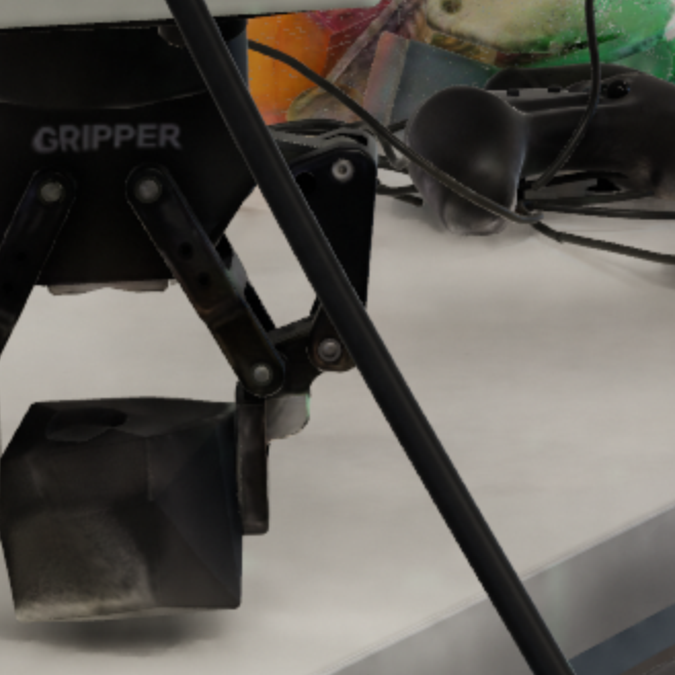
Looking through the camera, the small black block at (120, 522) is about 92.8cm away.
Along the camera's viewing axis, the spot at (665, 99) is 157.0cm out.
The distance from the camera to the spot at (13, 179) comes out to 93.1cm.
Measured from the camera, the spot at (13, 306) is 93.2cm away.
